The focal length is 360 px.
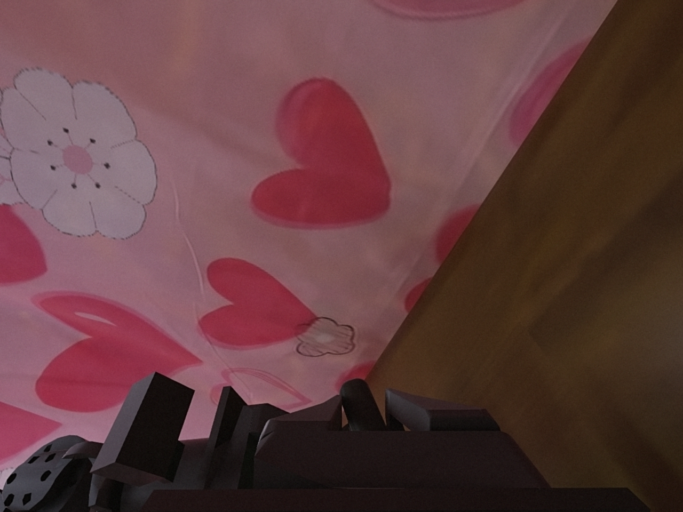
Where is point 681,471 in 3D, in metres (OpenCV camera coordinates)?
(0.156, 0.099, 0.164)

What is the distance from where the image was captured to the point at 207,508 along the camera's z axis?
0.072 metres

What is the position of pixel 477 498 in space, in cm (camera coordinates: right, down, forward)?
(2.8, 5.0, 7.5)

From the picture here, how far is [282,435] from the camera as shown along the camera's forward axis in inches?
3.82

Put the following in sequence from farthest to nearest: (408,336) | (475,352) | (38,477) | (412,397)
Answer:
(408,336), (475,352), (38,477), (412,397)

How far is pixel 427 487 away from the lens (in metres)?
0.081

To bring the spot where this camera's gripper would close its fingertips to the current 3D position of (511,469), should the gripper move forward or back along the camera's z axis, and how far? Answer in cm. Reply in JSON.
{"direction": "back", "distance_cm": 9.2}

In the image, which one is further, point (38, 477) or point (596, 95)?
point (596, 95)

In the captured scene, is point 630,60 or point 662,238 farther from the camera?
point 630,60

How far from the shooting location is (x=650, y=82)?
229 millimetres

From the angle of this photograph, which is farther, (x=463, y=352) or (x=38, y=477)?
(x=463, y=352)

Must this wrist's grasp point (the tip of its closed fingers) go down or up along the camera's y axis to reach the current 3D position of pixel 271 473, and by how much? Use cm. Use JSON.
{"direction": "up", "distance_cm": 1.9}

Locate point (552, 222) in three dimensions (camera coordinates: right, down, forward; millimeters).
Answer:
(163, -26, 277)

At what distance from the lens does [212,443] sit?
0.731 feet

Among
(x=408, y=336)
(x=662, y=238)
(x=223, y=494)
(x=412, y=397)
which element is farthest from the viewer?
(x=408, y=336)

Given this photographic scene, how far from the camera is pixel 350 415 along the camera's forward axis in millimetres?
162

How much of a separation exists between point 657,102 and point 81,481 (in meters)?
0.436

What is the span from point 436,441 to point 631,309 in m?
0.178

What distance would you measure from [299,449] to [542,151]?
12.44 inches

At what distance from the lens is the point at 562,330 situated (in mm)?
244

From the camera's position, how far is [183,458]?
0.740ft

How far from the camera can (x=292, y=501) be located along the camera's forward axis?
0.074 m

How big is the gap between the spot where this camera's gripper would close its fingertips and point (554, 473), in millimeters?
145

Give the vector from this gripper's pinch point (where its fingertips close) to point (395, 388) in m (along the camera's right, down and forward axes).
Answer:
(0.058, 0.097, 0.284)

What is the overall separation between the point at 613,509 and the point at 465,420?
0.035 m

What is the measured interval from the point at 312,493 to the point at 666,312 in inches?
8.20

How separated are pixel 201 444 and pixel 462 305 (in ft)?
0.854
